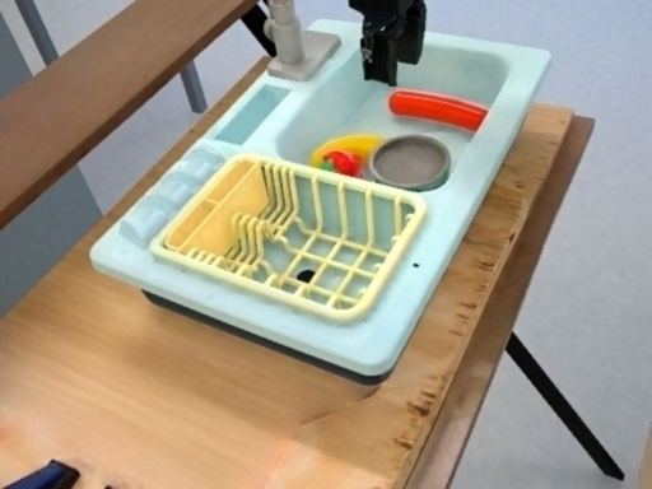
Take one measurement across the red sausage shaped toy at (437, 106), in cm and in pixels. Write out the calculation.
True span ≈ 2.6 cm
Endpoints: (434, 122), (440, 95)
Span in pixels = √((440 − 434)² + (122 − 95)²) = 28 px
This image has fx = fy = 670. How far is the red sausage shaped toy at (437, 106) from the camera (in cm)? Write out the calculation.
Depth = focal length × true span / span in pixels = 670 × 2.6 / 28 = 62.2 cm
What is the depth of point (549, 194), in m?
0.638
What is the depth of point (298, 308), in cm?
45.1
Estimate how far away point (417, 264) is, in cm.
47.1
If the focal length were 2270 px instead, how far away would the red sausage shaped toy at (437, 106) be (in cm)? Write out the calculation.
Depth = focal length × true span / span in pixels = 2270 × 2.6 / 28 = 210.8 cm
